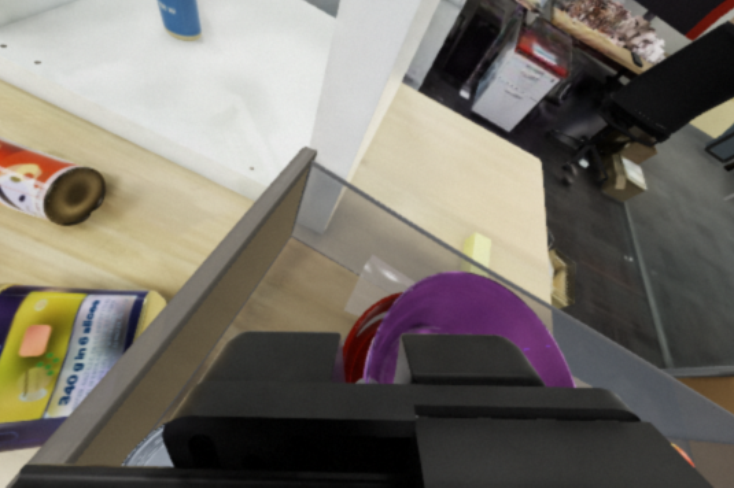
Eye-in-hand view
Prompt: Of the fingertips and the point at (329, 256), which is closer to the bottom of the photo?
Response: the fingertips

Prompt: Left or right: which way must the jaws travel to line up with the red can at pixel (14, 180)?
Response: left

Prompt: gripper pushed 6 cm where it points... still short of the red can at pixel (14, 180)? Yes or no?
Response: yes

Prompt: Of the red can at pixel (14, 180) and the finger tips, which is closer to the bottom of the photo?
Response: the finger tips

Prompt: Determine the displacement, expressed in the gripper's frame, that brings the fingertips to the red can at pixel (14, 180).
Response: left 26.7 cm, then up 9.2 cm, then forward 9.6 cm

